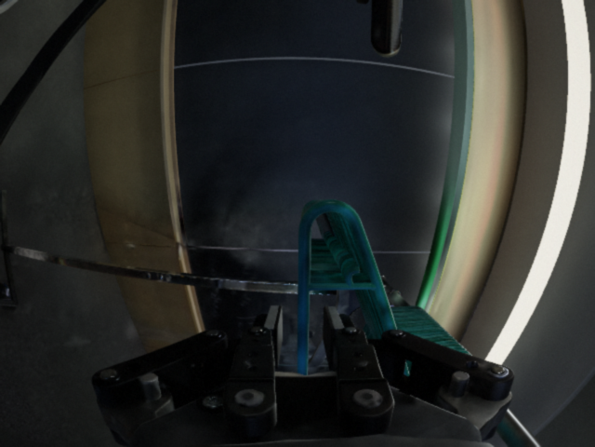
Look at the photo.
- distance camera the clothes rack at (x=6, y=248)
- roughly 630 mm
- Distance of the teal hanger at (x=367, y=254) from the lens?
- roughly 190 mm
- Determine whether the surface at (x=325, y=225) or the surface at (x=262, y=323) is closer to the camera.
- the surface at (x=262, y=323)
- Estimate the distance between the camera and the surface at (x=372, y=373).
- roughly 64 mm
- Need depth of the surface at (x=439, y=390) from the camera.
- roughly 66 mm
